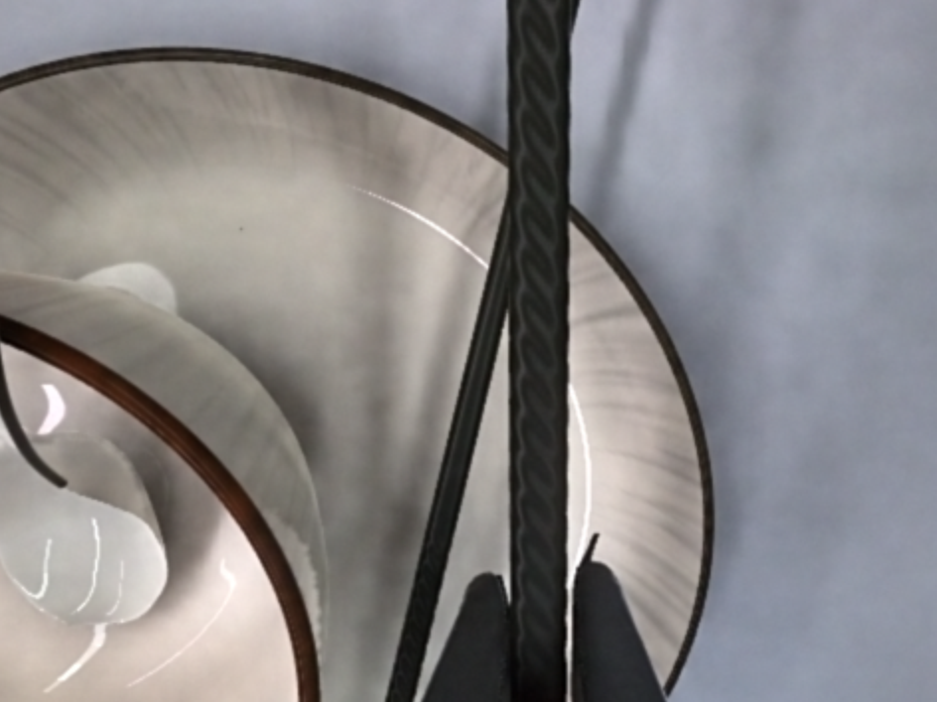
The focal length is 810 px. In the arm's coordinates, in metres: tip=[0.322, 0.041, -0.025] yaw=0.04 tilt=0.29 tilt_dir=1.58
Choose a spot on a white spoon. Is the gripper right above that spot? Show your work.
White spoon: pixel (70, 534)
Going straight down, the gripper lands at: (541, 369)
Gap right in the image ≈ -0.096 m
Gap up in the image ≈ -0.031 m
Image right, in the arm's axes = (cos(yaw), sin(yaw)) = (cos(0.04), sin(0.04)) = (0.999, 0.040)
Image up, in the arm's axes = (-sin(yaw), cos(yaw)) = (-0.040, 0.999)
Move = gap right × image right + gap up × image up = -0.096 × (0.999, 0.040) + (-0.031) × (-0.040, 0.999) = (-0.095, -0.035) m
New position = tip + move = (0.322, 0.041) + (-0.095, -0.035) = (0.227, 0.006) m
Length of the move = √((-0.095)² + (-0.035)²) = 0.101 m
Lined up (within 0.02 m)? 0.101 ≥ 0.02, so no
